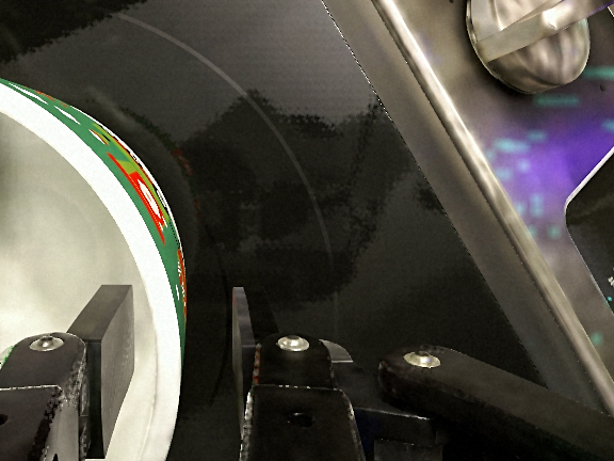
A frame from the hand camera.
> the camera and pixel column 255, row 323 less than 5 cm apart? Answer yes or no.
no
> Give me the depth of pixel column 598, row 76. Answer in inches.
about 9.5 in
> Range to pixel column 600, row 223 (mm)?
about 244 mm
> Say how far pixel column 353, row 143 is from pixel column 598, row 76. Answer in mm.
about 119 mm
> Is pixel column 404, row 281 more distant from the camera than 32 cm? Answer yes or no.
no
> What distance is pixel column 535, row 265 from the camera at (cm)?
about 21.0 cm
